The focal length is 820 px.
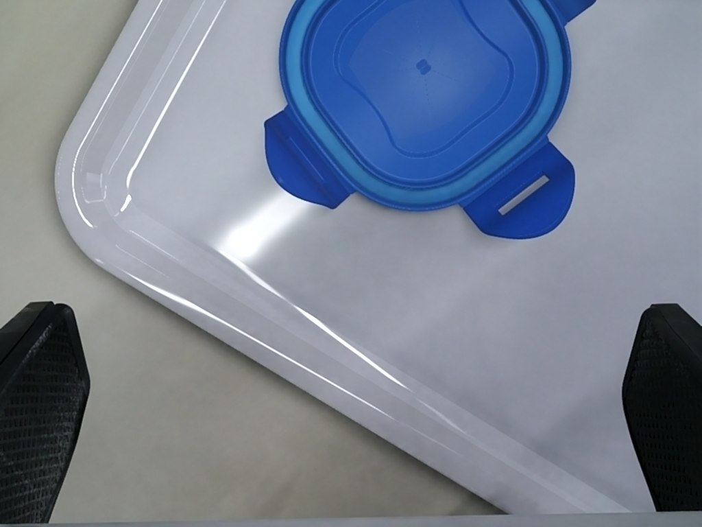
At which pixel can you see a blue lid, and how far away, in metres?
(456,77), 0.250 metres

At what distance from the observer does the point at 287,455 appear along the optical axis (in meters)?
0.279

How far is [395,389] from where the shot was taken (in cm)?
26.8

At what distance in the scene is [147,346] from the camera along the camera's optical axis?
0.274 metres

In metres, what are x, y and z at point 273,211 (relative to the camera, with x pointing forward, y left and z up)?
(0.263, 0.025, 0.017)

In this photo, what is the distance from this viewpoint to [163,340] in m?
0.274

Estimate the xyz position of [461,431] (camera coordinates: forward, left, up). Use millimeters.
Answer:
(270, -37, -55)

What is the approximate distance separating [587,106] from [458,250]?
60 millimetres

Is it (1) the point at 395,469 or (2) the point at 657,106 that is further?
(1) the point at 395,469

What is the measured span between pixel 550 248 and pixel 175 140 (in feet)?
0.410

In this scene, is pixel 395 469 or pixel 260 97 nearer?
pixel 260 97

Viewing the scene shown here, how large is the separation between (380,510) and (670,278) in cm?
12.4

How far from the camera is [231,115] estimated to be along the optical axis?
0.847 feet

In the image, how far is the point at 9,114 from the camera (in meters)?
0.263

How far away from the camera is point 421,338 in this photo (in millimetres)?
268

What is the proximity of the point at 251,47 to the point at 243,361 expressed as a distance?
10.3 cm

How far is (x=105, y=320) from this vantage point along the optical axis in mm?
273
